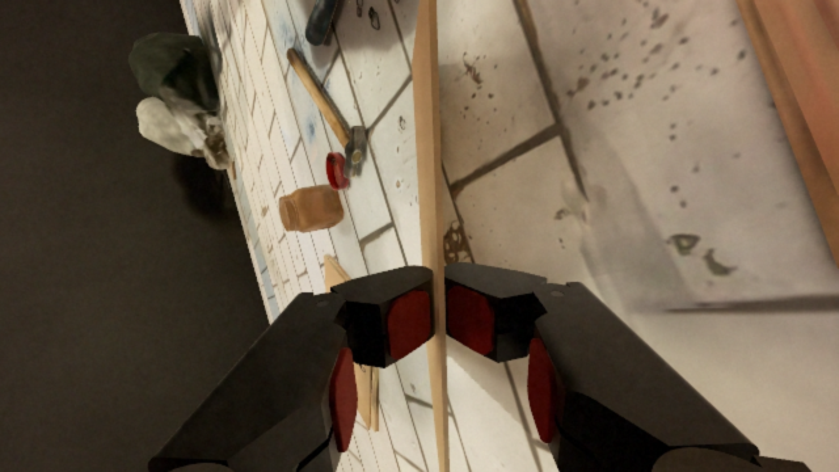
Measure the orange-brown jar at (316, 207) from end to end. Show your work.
Real size ≈ 11.4 cm
Opposite edges: (279, 214), (341, 203)
Size in the image = √((341 − 279)² + (214 − 203)²) = 63 px
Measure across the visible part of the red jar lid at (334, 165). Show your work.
Real size ≈ 6.4 cm
Opposite edges: (332, 152), (339, 189)
Size in the image = √((339 − 332)² + (189 − 152)²) = 38 px
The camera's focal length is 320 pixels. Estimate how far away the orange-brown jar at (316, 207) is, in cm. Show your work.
Distance = focal length × real size / size in the image = 320 × 11.4 / 63 = 57.9 cm
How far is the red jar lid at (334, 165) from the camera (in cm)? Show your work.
Distance = focal length × real size / size in the image = 320 × 6.4 / 38 = 53.9 cm
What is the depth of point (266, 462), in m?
0.092
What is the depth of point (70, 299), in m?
1.431
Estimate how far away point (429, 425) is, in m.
0.493
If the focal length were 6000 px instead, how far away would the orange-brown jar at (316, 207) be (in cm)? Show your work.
Distance = focal length × real size / size in the image = 6000 × 11.4 / 63 = 1085.7 cm
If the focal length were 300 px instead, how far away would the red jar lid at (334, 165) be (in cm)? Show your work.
Distance = focal length × real size / size in the image = 300 × 6.4 / 38 = 50.5 cm
